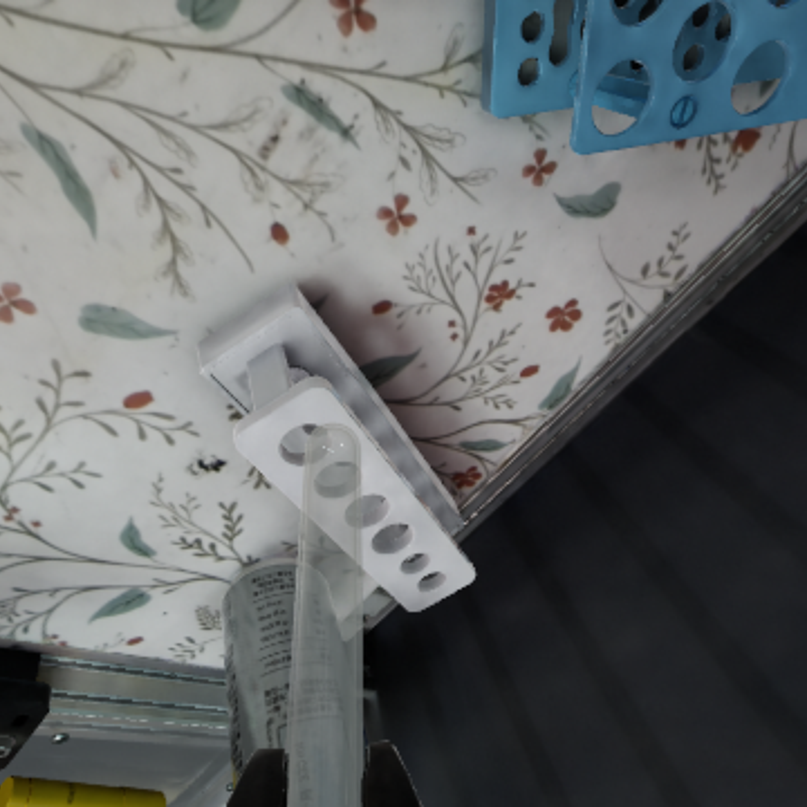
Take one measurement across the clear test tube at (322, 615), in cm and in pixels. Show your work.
Real size ≈ 1.2 cm
Edges: (294, 615), (362, 615)
Apparent size = 362 - 294 = 68 px
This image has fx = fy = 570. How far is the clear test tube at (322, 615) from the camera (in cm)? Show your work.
Distance = focal length · real size / apparent size = 570 · 1.2 / 68 = 10.1 cm
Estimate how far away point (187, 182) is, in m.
0.18
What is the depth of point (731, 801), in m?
0.24
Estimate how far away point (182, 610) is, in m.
0.30
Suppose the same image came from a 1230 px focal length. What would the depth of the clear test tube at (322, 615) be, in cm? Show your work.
Distance = focal length · real size / apparent size = 1230 · 1.2 / 68 = 21.7 cm
